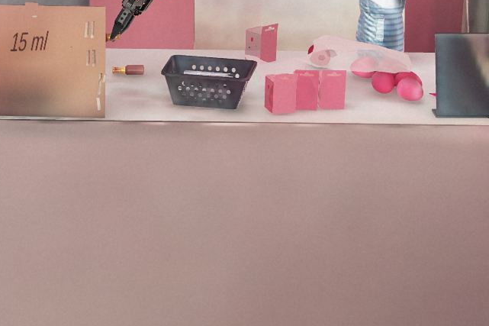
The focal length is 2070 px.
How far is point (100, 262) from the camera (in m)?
3.67
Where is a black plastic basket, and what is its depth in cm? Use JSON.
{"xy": [175, 71], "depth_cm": 374.1}
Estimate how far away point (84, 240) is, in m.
3.65
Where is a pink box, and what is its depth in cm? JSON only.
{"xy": [275, 93], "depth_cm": 361.6}
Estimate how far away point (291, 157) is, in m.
3.60
